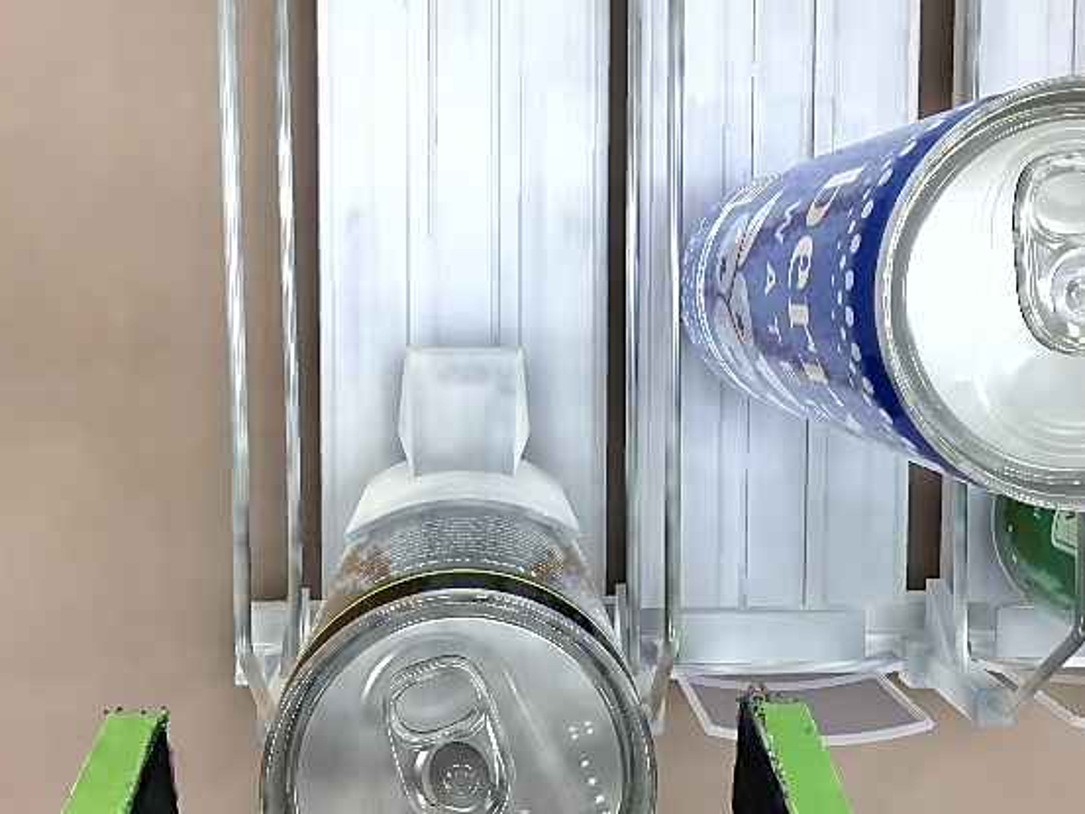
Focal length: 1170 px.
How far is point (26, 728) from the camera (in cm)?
27.3
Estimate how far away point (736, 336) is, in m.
0.212
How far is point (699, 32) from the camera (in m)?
0.266
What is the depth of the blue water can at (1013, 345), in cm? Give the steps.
Physical size ≈ 5.1 cm
Opposite edges: (936, 113), (1068, 511)
Size in the image = √((1068 − 936)² + (511 − 113)²) = 419 px
Distance from the camera = focal length × physical size / size in the image = 1170 × 5.1 / 419 = 14.2 cm
